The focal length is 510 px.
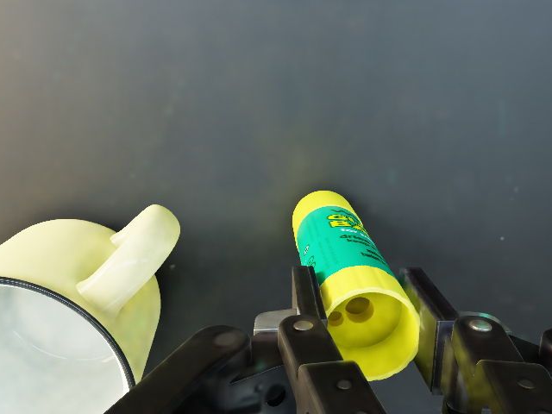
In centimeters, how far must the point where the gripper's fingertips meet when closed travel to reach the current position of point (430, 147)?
10.9

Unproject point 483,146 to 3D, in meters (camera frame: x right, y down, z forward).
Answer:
(0.099, -0.029, 0.251)

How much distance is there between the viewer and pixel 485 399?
0.324ft

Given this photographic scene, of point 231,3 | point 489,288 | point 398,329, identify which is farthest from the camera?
point 489,288

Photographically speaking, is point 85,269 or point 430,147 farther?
point 430,147

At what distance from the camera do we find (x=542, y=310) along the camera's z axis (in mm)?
277

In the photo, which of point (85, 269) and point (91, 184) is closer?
point (85, 269)

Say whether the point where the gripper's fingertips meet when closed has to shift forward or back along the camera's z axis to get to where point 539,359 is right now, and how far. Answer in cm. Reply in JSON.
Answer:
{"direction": "back", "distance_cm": 4.9}

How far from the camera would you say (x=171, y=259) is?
0.259 meters

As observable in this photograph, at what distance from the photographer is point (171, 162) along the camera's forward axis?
24.6 centimetres

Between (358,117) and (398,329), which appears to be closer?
(398,329)

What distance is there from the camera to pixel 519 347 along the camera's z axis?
0.126m

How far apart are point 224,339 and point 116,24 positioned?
16.9 centimetres

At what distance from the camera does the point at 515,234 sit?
26.4cm

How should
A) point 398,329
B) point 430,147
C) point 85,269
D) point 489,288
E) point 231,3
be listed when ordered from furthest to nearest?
point 489,288
point 430,147
point 231,3
point 85,269
point 398,329

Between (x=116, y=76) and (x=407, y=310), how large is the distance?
0.540 ft

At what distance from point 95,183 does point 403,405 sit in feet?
0.672

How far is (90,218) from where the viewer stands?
251mm

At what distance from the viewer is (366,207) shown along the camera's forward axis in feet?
0.841

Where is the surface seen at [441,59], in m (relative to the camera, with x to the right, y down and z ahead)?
(0.075, -0.067, 0.239)

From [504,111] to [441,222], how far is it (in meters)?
0.060

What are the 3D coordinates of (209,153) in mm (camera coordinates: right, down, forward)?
(-32, -26, 245)

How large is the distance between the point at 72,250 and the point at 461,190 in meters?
0.183

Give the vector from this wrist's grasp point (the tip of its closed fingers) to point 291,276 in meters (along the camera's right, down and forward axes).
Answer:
(-0.018, 0.007, 0.094)

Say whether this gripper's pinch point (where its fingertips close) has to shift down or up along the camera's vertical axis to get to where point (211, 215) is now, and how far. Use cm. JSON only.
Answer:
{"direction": "up", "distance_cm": 2.5}

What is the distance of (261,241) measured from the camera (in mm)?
259

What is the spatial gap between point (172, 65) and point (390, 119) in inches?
4.12
